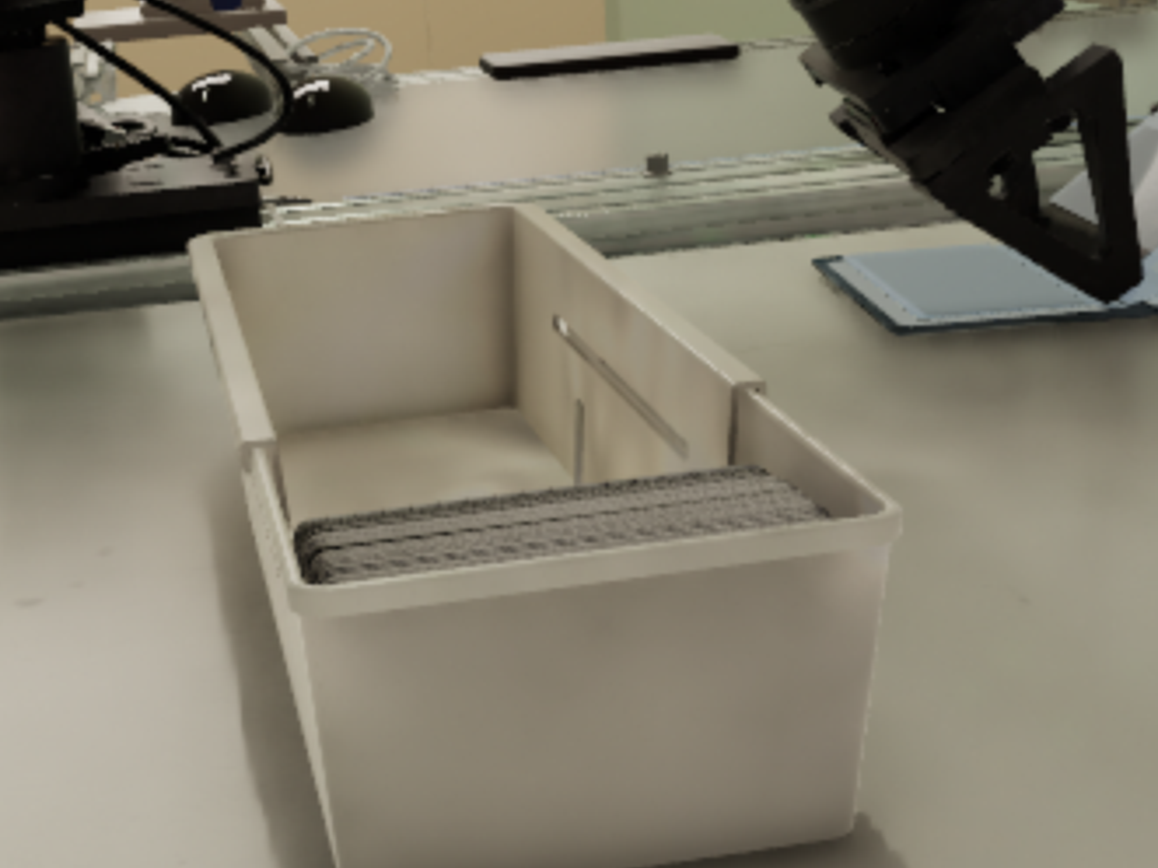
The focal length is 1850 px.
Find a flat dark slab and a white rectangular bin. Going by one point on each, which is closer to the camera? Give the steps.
Flat dark slab: pixel (544, 64), depth ~ 122.2 cm
White rectangular bin: pixel (645, 726), depth ~ 29.5 cm
Comparison: 29.5 < 122.2
Answer: white rectangular bin
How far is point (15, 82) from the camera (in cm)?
72.7
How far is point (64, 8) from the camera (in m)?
0.76
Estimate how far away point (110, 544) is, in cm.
47.5
